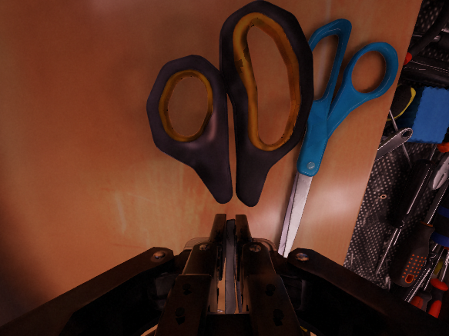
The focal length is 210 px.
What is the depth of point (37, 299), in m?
0.22
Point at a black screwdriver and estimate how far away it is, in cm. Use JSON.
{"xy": [414, 178], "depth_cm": 27.6}
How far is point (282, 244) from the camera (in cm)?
18.7
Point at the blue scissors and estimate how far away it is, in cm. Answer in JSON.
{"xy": [317, 122], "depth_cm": 15.7}
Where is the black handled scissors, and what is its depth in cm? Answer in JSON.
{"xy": [283, 31], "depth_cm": 9.3}
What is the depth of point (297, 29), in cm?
9.2
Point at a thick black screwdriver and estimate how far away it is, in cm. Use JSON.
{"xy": [423, 68], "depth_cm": 23.9}
